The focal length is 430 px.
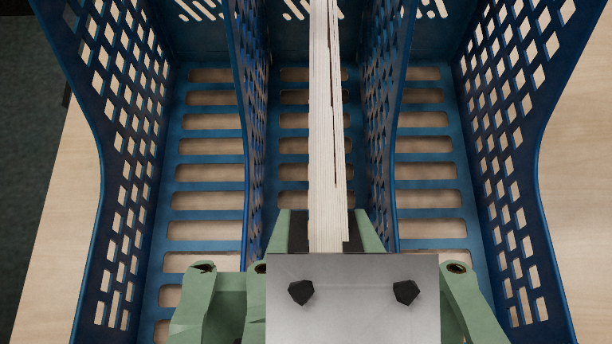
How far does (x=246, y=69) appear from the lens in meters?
0.24

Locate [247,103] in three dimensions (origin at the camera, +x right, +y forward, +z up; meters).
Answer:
(-0.033, 0.245, 0.039)

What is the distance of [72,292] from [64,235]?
0.05 meters

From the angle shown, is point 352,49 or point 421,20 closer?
point 421,20

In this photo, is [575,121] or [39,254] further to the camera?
[575,121]

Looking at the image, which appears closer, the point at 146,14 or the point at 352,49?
the point at 146,14

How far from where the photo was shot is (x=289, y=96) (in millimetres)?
381

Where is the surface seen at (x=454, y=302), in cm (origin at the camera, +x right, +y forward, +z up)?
(4.2, 12.1, -3.7)

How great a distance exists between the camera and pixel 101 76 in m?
0.25

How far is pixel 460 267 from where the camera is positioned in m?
0.14

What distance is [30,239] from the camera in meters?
0.99

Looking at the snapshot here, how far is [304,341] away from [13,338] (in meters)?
0.32

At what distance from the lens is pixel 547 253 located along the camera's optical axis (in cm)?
23.1

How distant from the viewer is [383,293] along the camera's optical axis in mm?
67

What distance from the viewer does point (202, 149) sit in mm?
360

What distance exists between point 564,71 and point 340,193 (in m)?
0.14

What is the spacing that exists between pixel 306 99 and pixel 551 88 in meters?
0.20
